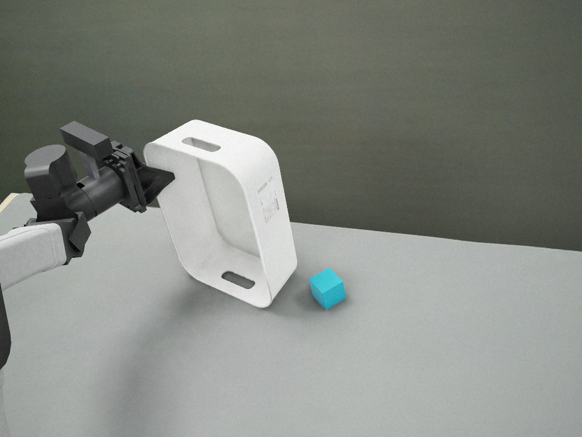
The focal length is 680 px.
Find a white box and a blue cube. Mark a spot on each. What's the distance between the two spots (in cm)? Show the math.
White box: pixel (221, 167), depth ≈ 110.4 cm
Blue cube: pixel (324, 285), depth ≈ 106.6 cm
Gap in the image plane ≈ 24.9 cm
Depth gap = 110.4 − 106.6 = 3.8 cm
Distance = √(gap in the image plane² + depth gap²) = √(24.9² + 3.8²) = 25.2 cm
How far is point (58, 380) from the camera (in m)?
1.071
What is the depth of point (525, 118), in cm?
170.9
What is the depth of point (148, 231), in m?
1.308
